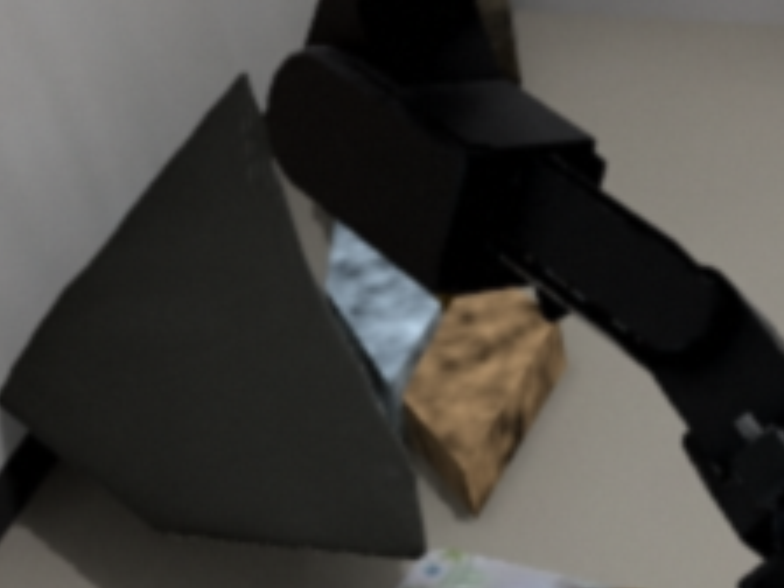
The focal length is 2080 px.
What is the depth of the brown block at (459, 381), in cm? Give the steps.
Real span ≈ 15.9 cm
Edges: (420, 358), (531, 424)
Span in the image = √((531 − 420)² + (424 − 358)²) = 129 px
Distance = focal length × real span ÷ span in the image = 2080 × 15.9 ÷ 129 = 256.4 cm
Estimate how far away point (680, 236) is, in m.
2.797
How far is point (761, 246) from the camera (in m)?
2.751
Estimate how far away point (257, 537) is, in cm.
224.7
